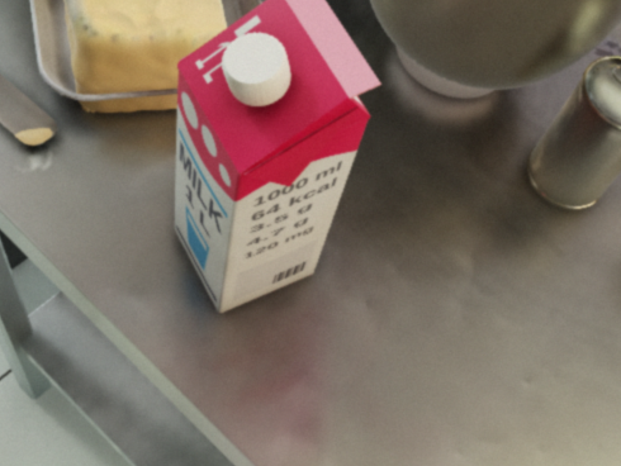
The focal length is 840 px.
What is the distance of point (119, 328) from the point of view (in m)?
0.538

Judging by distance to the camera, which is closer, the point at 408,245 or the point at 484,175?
the point at 408,245

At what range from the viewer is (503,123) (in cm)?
66.8

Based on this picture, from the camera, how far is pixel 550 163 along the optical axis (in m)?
0.614

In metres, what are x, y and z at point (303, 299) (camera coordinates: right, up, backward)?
(-0.004, -0.045, -0.567)

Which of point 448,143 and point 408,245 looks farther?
point 448,143

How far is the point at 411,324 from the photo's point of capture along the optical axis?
570mm

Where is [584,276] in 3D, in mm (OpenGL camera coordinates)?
(203, -32, -610)

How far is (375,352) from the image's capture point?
55.6cm

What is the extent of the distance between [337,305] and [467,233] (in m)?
0.117

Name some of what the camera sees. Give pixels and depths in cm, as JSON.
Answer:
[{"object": "silver tin can", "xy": [615, 124], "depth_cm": 54.8}]

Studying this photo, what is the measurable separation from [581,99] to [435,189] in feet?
0.407

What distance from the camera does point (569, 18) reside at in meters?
0.513

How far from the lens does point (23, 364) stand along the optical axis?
122.3 centimetres

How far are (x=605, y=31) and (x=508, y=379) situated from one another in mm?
240

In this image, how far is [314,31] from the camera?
41.0 centimetres

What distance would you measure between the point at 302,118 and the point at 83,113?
0.872 ft

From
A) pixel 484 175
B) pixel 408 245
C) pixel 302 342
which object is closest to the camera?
pixel 302 342
